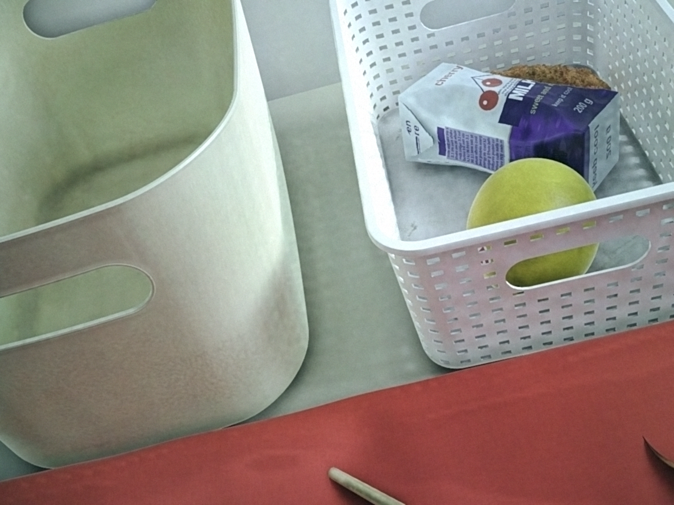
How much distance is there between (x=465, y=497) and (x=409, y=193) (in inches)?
7.19

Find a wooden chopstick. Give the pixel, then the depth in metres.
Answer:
(350, 480), 0.325 metres

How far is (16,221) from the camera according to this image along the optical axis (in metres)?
0.474

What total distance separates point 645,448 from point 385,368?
0.382ft

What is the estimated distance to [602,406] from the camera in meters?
0.312

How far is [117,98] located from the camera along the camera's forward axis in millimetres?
504

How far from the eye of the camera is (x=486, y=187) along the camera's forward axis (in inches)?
14.16

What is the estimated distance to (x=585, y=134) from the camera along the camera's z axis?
1.217ft

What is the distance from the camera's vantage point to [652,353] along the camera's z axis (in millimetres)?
320

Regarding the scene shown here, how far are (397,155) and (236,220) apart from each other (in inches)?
7.45

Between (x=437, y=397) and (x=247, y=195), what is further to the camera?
(x=437, y=397)

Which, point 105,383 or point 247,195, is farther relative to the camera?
point 105,383

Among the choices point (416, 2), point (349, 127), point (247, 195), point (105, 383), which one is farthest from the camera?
point (416, 2)

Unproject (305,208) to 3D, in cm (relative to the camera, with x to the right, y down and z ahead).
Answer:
(-1.7, -2.5, 46.1)

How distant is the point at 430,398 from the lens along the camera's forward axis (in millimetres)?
336

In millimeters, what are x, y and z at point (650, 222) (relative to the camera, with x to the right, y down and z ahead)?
(114, -11, 301)

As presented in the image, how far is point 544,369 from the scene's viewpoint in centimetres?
32.7

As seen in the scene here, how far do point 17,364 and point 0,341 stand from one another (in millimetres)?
117
